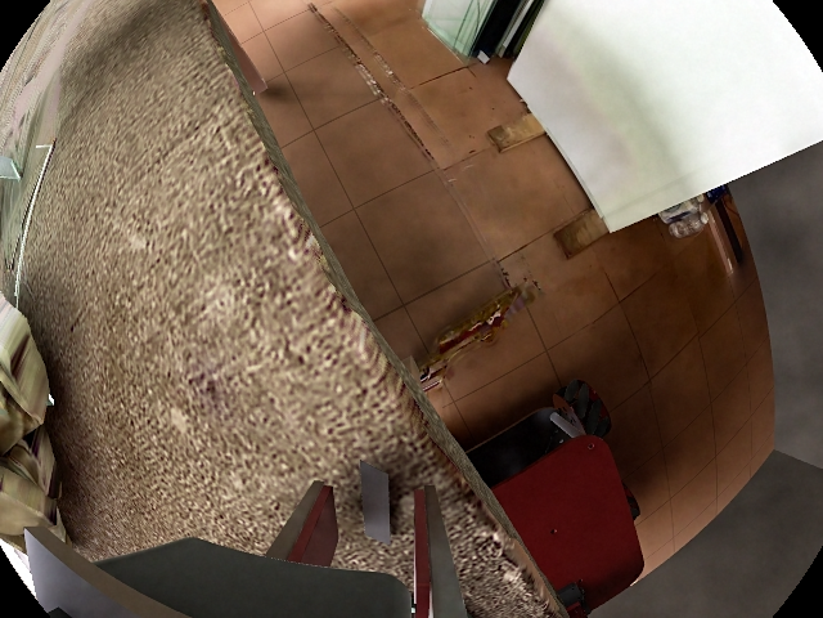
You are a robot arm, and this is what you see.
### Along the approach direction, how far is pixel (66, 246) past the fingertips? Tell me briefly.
About 7 mm.

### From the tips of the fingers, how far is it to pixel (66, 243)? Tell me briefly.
Around 192 mm, I'd say.

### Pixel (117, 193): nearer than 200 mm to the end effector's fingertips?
Yes.

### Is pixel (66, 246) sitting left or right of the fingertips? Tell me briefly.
Going by the photo, left.

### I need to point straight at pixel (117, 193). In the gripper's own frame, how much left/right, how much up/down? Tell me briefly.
Move 118 mm to the left and 118 mm up.

